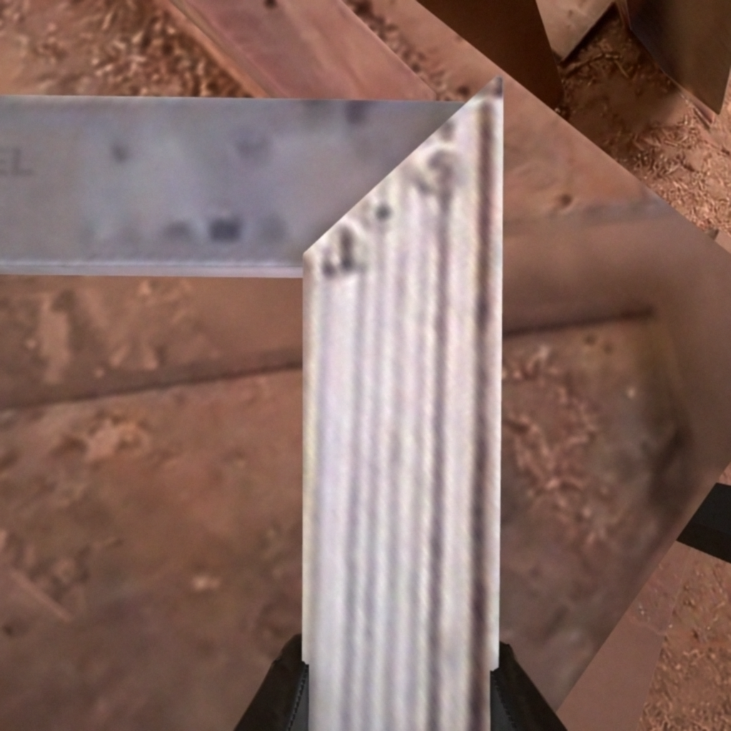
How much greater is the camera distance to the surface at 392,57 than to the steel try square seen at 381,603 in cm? Around 7.8 centimeters.
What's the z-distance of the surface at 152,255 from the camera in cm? Around 9.3 centimeters.
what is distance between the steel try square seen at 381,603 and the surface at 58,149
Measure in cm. Around 10.8 centimeters.
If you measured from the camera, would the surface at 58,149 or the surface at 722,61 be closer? The surface at 58,149.
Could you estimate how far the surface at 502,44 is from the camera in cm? Around 81.9 centimeters.
